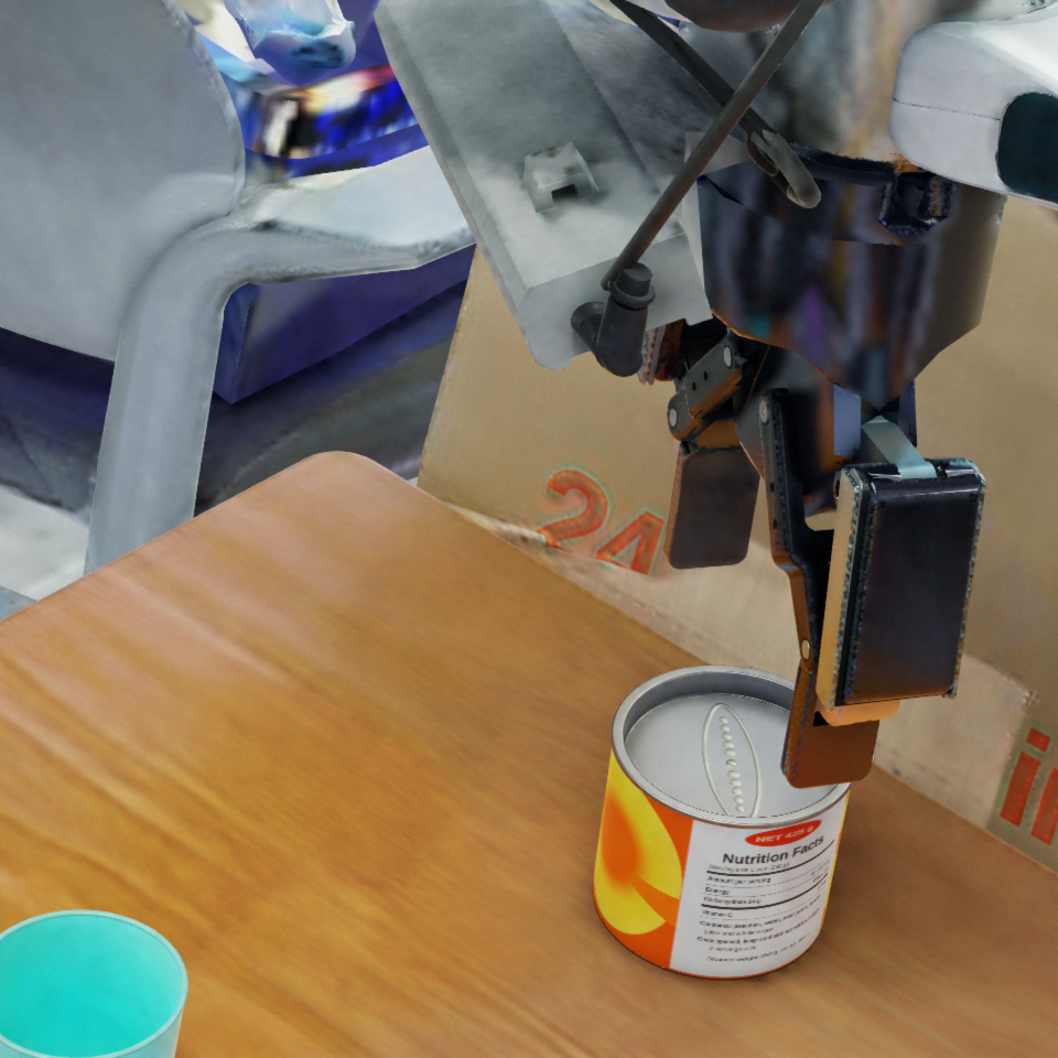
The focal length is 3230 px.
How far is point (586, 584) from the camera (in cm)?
102.1
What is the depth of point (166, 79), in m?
1.319
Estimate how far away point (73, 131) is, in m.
1.336
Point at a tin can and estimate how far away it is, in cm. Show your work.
Pixel: (740, 876)
Edge pixels: (597, 853), (828, 894)
Size in pixels = √((828 - 597)² + (894 - 853)²) = 235 px
True size ≈ 6.3 cm
Depth = focal length × true size / size in pixels = 3230 × 6.3 / 235 = 86.6 cm
